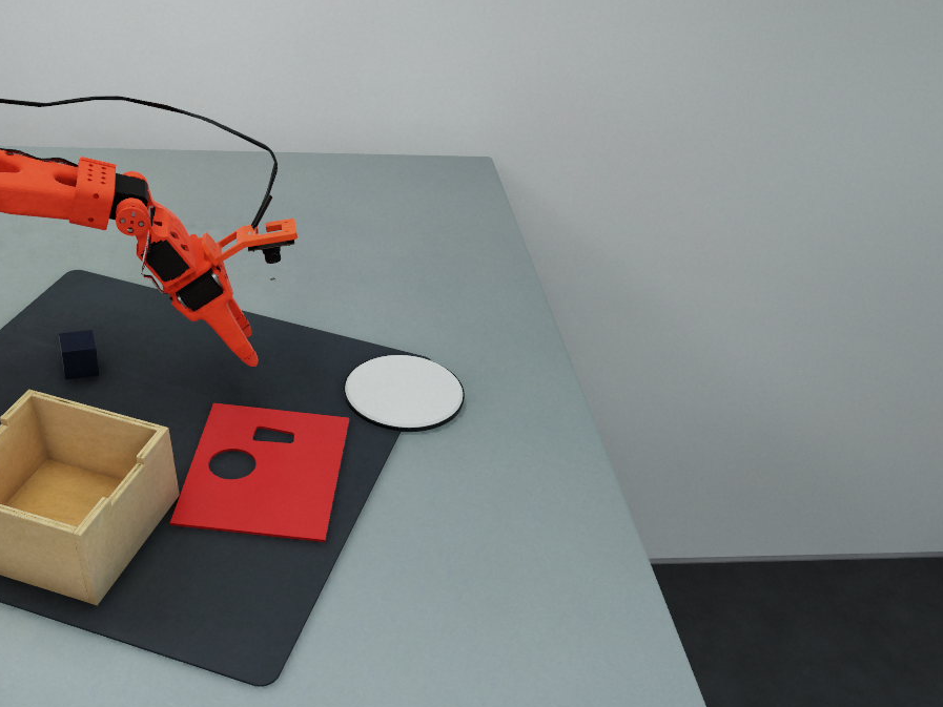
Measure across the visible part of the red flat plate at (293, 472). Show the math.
True size ≈ 11.8 cm
Opposite edges: (191, 463), (337, 480)
Apparent size = √((337 - 191)² + (480 - 463)²) = 147 px
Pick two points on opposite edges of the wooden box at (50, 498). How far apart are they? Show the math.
True size ≈ 14.0 cm
Opposite edges: (24, 582), (80, 403)
Apparent size = √((80 - 24)² + (582 - 403)²) = 188 px
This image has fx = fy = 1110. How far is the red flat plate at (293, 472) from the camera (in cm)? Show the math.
Distance = focal length × true size / apparent size = 1110 × 11.8 / 147 = 89.1 cm
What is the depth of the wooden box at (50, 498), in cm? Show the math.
Distance = focal length × true size / apparent size = 1110 × 14.0 / 188 = 82.7 cm
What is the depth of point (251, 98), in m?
1.344
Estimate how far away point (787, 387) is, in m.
1.724
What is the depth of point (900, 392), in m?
1.757
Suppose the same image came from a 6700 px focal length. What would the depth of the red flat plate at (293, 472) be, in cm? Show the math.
Distance = focal length × true size / apparent size = 6700 × 11.8 / 147 = 537.8 cm
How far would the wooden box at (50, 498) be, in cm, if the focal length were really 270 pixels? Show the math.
Distance = focal length × true size / apparent size = 270 × 14.0 / 188 = 20.1 cm
